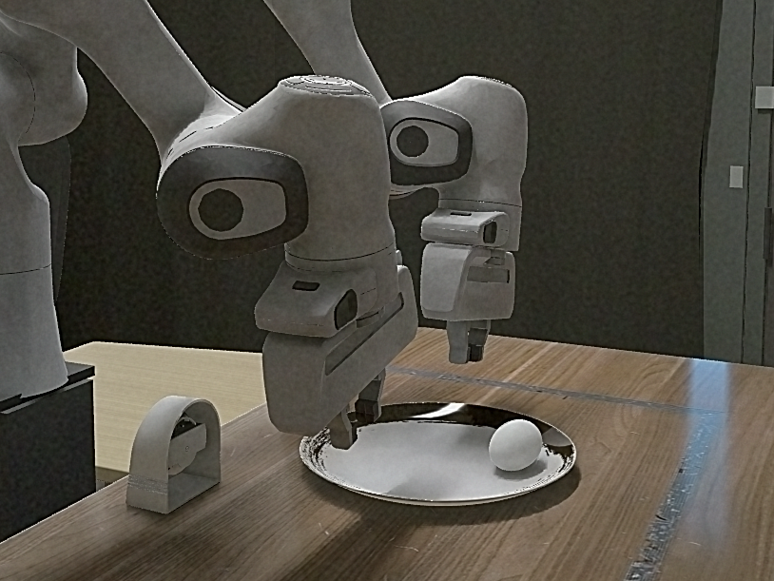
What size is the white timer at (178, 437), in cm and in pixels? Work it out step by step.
True size ~ 9.6 cm
Edge pixels: (170, 512), (184, 396)
Size in the image = sqrt((184 - 170)**2 + (512 - 396)**2) = 117 px
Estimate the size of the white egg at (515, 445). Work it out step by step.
True size ~ 4.9 cm
Edge pixels: (489, 445), (541, 445)
Size in the image = 541 - 489 = 52 px
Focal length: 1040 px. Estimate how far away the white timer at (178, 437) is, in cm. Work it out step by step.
Distance = focal length * true size / size in the image = 1040 * 9.6 / 117 = 85.3 cm
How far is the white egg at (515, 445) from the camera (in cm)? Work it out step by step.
Distance = focal length * true size / size in the image = 1040 * 4.9 / 52 = 98.0 cm
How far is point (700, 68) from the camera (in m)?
2.418
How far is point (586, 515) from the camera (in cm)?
87.2
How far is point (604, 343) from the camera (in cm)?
256.9
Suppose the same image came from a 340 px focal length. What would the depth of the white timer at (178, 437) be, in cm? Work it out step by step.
Distance = focal length * true size / size in the image = 340 * 9.6 / 117 = 27.9 cm
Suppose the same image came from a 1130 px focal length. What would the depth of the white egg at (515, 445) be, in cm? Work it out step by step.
Distance = focal length * true size / size in the image = 1130 * 4.9 / 52 = 106.5 cm
